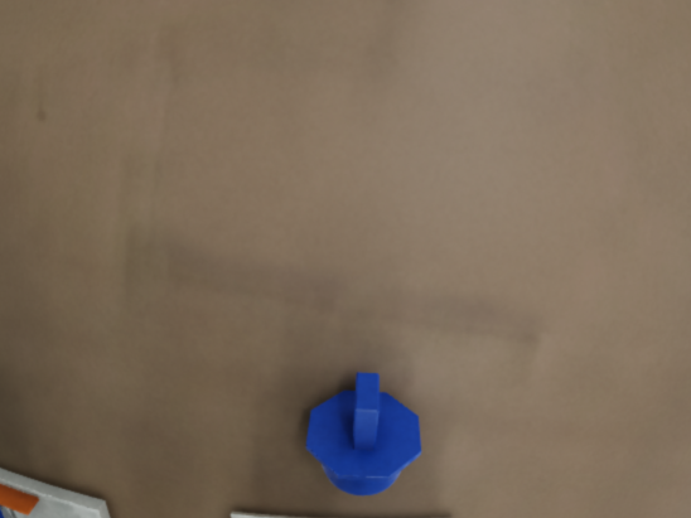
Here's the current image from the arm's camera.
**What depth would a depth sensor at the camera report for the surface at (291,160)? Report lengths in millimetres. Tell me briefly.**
In this image, the depth of the surface at (291,160) is roughly 243 mm.

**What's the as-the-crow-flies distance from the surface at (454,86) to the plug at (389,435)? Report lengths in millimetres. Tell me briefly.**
Measured in 3D, the distance from the surface at (454,86) to the plug at (389,435) is 194 mm.

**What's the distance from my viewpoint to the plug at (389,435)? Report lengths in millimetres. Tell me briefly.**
From the lens, the plug at (389,435) is about 235 mm away.

